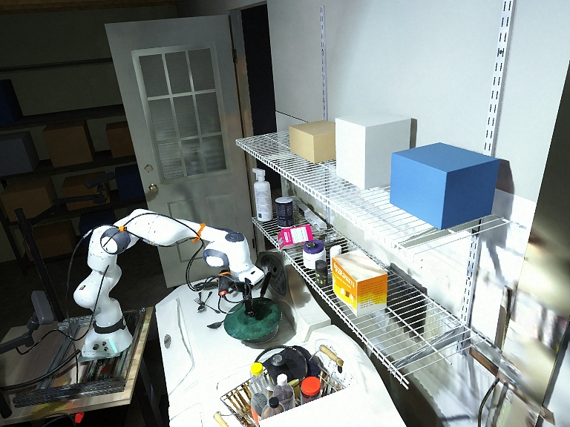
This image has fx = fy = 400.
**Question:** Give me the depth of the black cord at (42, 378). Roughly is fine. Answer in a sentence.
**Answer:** The depth is 1.7 metres.

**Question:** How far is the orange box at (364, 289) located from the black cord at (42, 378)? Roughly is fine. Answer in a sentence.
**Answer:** It's about 1.4 metres.

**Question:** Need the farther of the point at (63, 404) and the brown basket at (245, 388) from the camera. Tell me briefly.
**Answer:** The point at (63, 404).

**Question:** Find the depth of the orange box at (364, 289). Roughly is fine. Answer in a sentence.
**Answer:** That's 1.3 metres.

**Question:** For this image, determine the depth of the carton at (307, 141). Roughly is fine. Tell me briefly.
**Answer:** Close to 1.5 metres.

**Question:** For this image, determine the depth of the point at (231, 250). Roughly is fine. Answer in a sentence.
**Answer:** It's roughly 1.4 metres from the lens.

